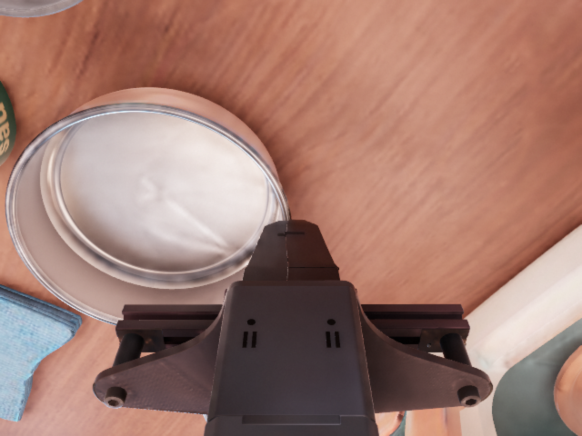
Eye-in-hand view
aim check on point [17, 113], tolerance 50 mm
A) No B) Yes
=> A)
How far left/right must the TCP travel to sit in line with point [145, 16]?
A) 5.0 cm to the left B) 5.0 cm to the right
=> A)
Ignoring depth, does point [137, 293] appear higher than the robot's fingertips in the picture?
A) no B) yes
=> A)
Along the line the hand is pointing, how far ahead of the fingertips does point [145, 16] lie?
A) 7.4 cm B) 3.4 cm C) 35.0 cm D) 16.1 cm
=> B)
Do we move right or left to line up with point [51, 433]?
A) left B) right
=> A)
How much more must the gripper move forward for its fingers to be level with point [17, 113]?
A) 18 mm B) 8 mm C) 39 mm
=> C)
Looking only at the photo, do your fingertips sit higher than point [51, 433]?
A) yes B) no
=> A)
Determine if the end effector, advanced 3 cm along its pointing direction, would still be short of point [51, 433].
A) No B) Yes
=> B)
